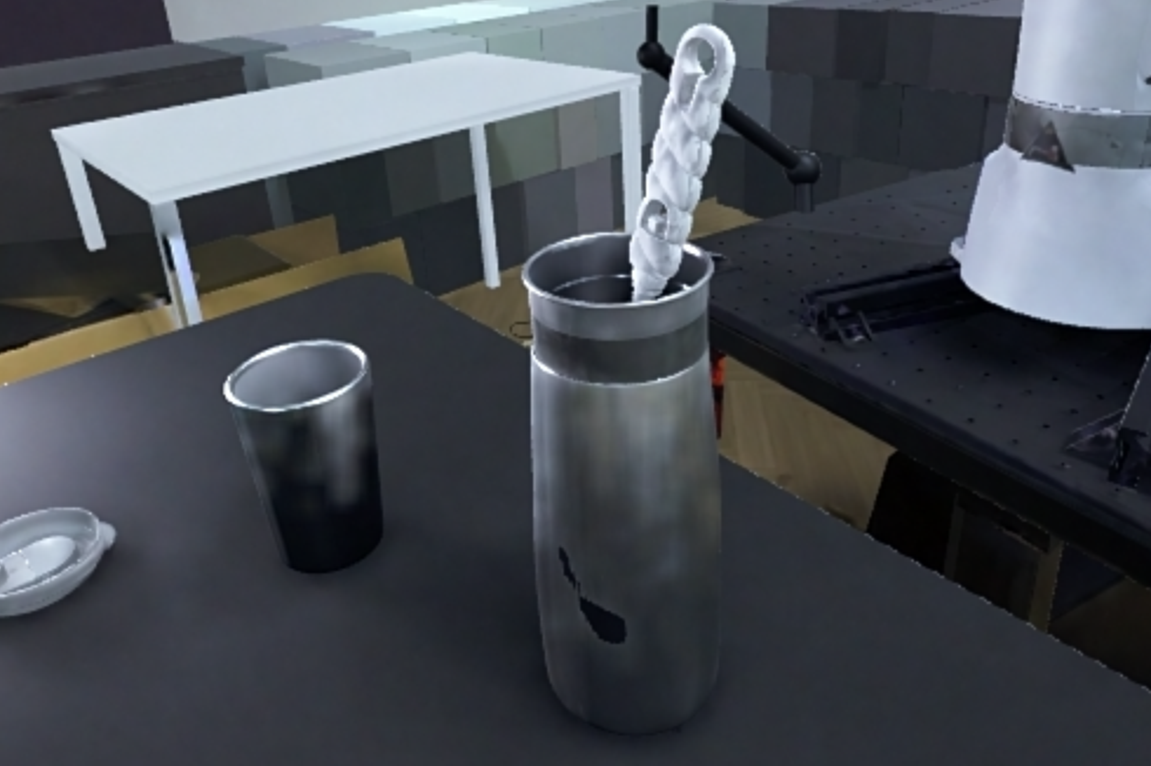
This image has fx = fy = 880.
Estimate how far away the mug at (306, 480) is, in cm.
54.7
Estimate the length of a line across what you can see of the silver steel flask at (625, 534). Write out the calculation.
Real size: about 24.0 cm
Edge pixels: (616, 233), (632, 735)
Apparent size = sqrt((632 - 616)^2 + (735 - 233)^2) = 502 px
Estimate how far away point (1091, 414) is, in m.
0.566
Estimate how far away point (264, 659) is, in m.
0.490
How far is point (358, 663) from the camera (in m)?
0.483
